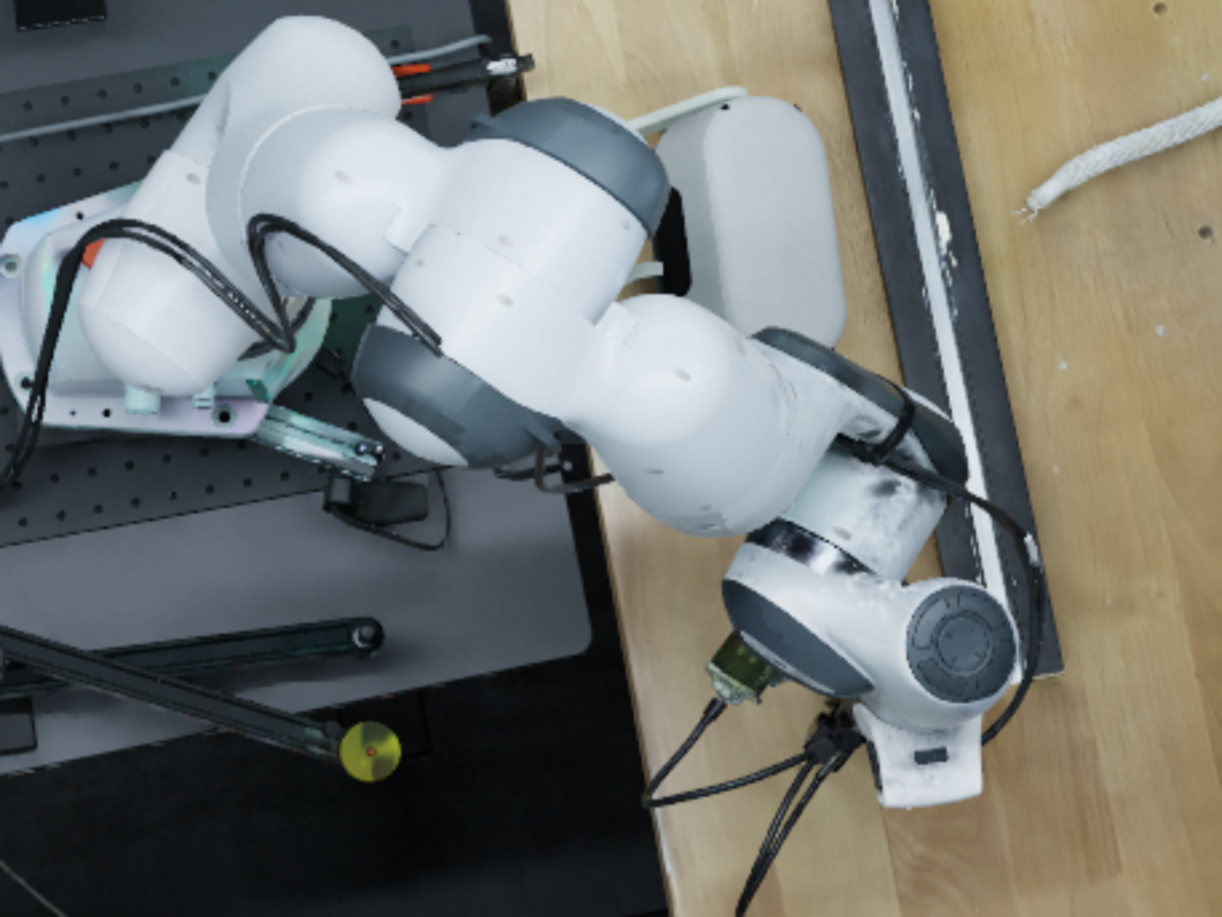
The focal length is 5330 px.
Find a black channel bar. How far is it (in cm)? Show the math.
Pixel: (913, 140)
Edge pixels: (866, 210), (967, 190)
Size in the image = √((967 - 866)² + (210 - 190)²) = 103 px
True size ≈ 7.1 cm
Depth = focal length × true size / size in the image = 5330 × 7.1 / 103 = 367.4 cm
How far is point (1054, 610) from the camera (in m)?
3.60
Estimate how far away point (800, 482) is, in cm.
304.6
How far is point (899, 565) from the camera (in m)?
3.22
